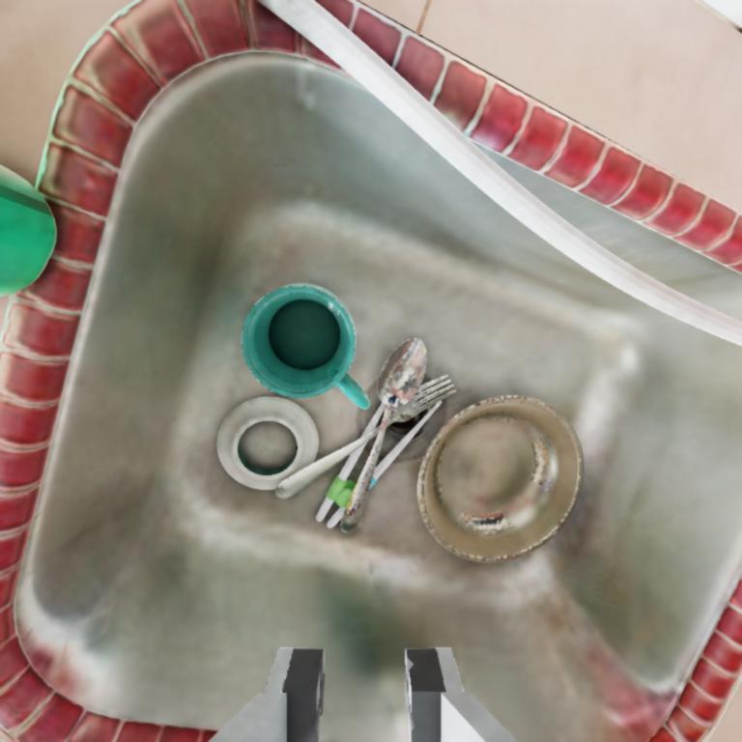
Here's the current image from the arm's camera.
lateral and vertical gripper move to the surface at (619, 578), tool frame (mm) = right by 212; down by 83
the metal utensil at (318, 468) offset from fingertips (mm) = left by 46; up by 4; forward by 200
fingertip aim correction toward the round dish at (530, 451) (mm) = right by 164; up by 9
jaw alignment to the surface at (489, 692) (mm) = right by 93; down by 154
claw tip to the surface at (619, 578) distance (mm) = 289
